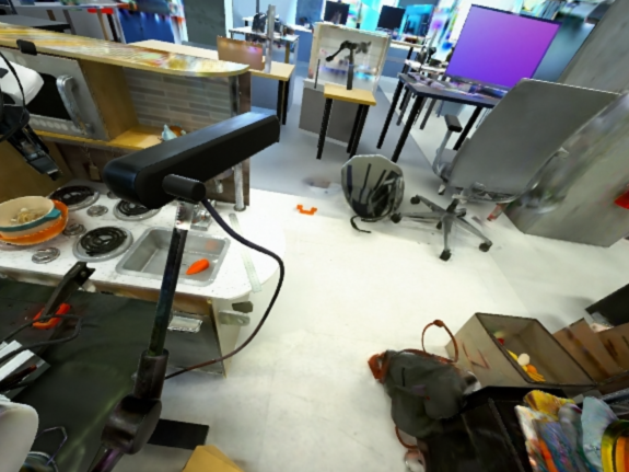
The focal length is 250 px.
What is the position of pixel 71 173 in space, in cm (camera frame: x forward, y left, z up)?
(81.4, 84.2, 21.5)

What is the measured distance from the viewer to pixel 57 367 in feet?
1.054

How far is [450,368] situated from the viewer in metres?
0.859

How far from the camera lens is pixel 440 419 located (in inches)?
32.32

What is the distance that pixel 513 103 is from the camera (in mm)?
1167

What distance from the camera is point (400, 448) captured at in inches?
36.07

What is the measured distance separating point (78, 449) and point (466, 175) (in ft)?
5.739

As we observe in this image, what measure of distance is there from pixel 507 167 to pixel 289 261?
1322 millimetres

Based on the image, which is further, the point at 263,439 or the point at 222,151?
the point at 263,439

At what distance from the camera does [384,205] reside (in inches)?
75.98

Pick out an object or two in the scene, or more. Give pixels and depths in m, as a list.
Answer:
- grey chair (517, 144): 1.347 m
- bag (445, 378): 0.838 m

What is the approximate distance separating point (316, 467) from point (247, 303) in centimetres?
63.2

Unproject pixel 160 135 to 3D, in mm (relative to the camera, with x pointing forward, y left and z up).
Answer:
(642, 413, 267)

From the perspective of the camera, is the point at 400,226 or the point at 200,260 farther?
the point at 400,226

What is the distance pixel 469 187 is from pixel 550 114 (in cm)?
43.3

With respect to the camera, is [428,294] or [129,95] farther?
[428,294]

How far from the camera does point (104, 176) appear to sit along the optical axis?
0.498 feet

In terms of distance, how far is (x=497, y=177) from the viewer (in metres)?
1.480
